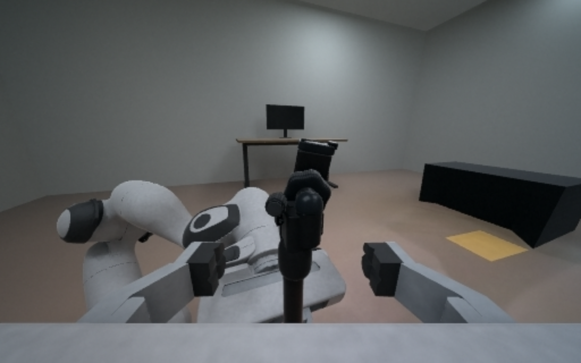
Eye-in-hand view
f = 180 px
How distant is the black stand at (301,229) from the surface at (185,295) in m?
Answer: 0.086 m
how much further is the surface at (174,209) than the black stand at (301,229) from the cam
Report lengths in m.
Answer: 0.300 m
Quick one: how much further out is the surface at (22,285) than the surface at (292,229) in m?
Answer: 0.860 m
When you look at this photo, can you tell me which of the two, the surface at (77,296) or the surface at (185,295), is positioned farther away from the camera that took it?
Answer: the surface at (77,296)
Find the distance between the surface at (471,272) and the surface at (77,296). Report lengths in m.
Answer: 2.224 m
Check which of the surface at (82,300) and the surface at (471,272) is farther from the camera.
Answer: the surface at (471,272)
